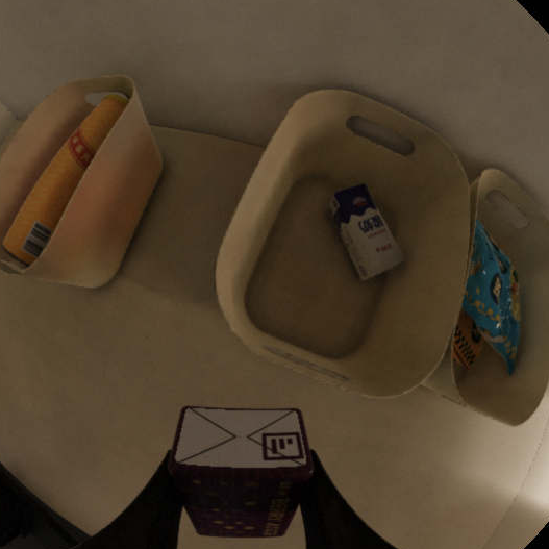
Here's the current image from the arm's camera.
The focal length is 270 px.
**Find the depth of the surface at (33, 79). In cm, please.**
~23.0cm.

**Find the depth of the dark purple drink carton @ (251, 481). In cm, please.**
~6.9cm.

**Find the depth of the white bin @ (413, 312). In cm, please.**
~22.1cm.

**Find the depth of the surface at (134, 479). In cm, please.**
~24.3cm.

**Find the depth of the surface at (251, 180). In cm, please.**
~17.7cm.

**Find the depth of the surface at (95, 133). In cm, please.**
~20.3cm.

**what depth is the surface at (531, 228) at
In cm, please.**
~22.5cm.

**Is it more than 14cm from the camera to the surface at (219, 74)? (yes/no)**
Yes.

